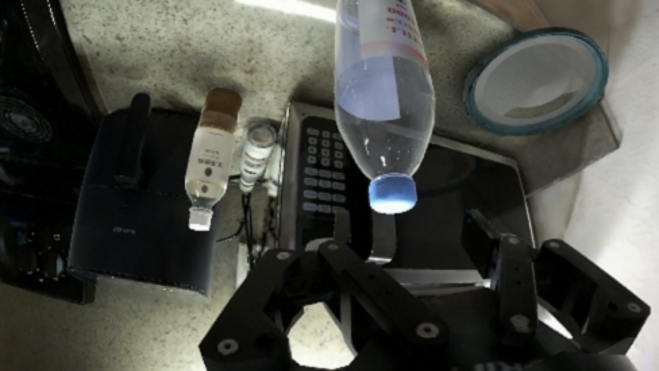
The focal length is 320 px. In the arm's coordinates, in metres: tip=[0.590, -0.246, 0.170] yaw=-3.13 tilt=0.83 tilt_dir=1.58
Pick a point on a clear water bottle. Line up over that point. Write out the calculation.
Clear water bottle: at (380, 95)
Where the gripper would land: (393, 101)
Error right in the picture: about -0.009 m
Error up in the picture: about 0.000 m
Picture right, in the arm's axes = (cos(yaw), sin(yaw)) = (cos(-3.13), sin(-3.13)) = (-1.000, -0.012)
Picture up, in the arm's axes = (-sin(yaw), cos(yaw)) = (0.012, -1.000)
Move = error right * picture right + error up * picture up = -0.009 * (-1.000, -0.012) + 0.000 * (0.012, -1.000) = (0.009, 0.000) m
Goal = tip + move = (0.590, -0.246) + (0.009, 0.000) = (0.599, -0.246) m
Distance to move = sqrt(0.009^2 + 0.000^2) = 0.009 m
Lined up before moving (within 0.02 m)? 0.009 < 0.02, so yes
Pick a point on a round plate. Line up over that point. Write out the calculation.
Round plate: at (507, 73)
Where the gripper would land: (393, 101)
Error right in the picture: about 0.211 m
Error up in the picture: about -0.144 m, after correcting for the viewing angle (in raw pixels, the point is above the landing spot)
Picture right, in the arm's axes = (cos(yaw), sin(yaw)) = (cos(-3.13), sin(-3.13)) = (-1.000, -0.012)
Picture up, in the arm's axes = (-sin(yaw), cos(yaw)) = (0.012, -1.000)
Move = error right * picture right + error up * picture up = 0.211 * (-1.000, -0.012) + (-0.144) * (0.012, -1.000) = (-0.213, 0.141) m
Goal = tip + move = (0.590, -0.246) + (-0.213, 0.141) = (0.377, -0.105) m
Distance to move = sqrt((-0.213)^2 + 0.141^2) = 0.255 m
Lined up before moving (within 0.02 m)? 0.255 >= 0.02, so no
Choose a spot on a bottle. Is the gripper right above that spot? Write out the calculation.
Bottle: at (204, 188)
Where the gripper would land: (393, 101)
Error right in the picture: about -0.215 m
Error up in the picture: about -0.182 m
Picture right, in the arm's axes = (cos(yaw), sin(yaw)) = (cos(-3.13), sin(-3.13)) = (-1.000, -0.012)
Picture up, in the arm's axes = (-sin(yaw), cos(yaw)) = (0.012, -1.000)
Move = error right * picture right + error up * picture up = -0.215 * (-1.000, -0.012) + (-0.182) * (0.012, -1.000) = (0.213, 0.185) m
Goal = tip + move = (0.590, -0.246) + (0.213, 0.185) = (0.803, -0.061) m
Distance to move = sqrt(0.213^2 + 0.185^2) = 0.282 m
Lined up (within 0.02 m)? 0.282 >= 0.02, so no
